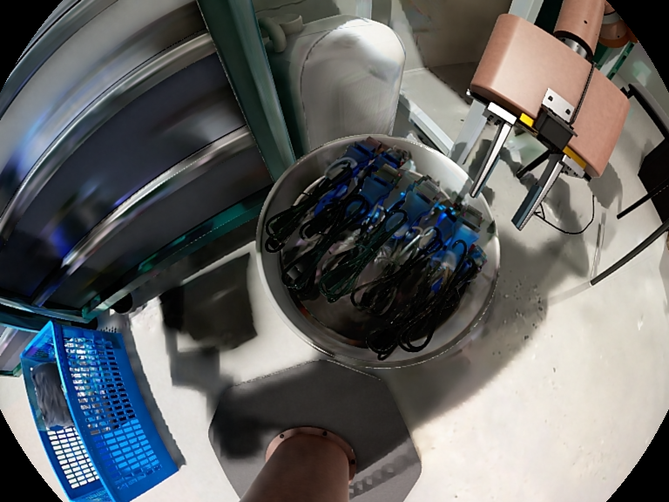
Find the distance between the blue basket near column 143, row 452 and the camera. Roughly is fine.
around 0.38 meters
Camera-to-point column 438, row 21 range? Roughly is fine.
around 0.64 meters
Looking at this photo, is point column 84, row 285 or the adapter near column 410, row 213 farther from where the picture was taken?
point column 84, row 285
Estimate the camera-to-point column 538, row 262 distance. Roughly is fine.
around 0.58 meters
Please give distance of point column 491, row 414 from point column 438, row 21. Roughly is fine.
around 1.32 meters
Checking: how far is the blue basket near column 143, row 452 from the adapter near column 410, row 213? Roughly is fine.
around 0.82 meters
